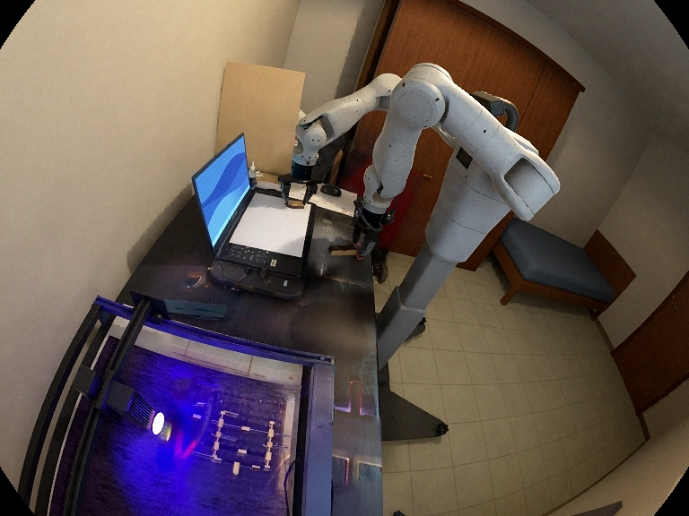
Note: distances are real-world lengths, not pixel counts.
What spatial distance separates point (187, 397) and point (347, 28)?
2.339 m

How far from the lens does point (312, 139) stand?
0.742 m

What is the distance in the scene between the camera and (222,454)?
363 mm

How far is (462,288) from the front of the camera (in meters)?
2.207

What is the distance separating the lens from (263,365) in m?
0.524

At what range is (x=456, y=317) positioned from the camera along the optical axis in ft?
6.311

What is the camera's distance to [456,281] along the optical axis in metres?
2.258

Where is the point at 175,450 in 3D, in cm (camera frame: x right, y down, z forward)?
(-29.2, 33.3, 33.6)

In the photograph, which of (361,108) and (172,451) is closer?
(172,451)

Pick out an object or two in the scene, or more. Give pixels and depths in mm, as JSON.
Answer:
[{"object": "laptop riser board", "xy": [225, 271], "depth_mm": 672}, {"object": "dark teal strip", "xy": [217, 311], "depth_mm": 597}, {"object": "black laptop", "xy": [223, 196], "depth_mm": 715}, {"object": "laser cutter", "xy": [320, 418], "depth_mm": 418}, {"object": "white paper sheet", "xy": [261, 224], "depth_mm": 832}]

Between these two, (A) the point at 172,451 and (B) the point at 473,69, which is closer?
(A) the point at 172,451

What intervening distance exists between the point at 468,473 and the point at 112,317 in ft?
5.433

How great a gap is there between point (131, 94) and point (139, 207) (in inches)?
12.37

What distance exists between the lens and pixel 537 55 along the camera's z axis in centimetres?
118.3

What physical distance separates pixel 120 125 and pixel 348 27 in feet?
6.323

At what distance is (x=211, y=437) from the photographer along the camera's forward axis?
37.9 centimetres

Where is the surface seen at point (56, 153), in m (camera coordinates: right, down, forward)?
(-0.498, -0.181, 0.269)

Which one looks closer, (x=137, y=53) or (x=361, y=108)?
(x=137, y=53)
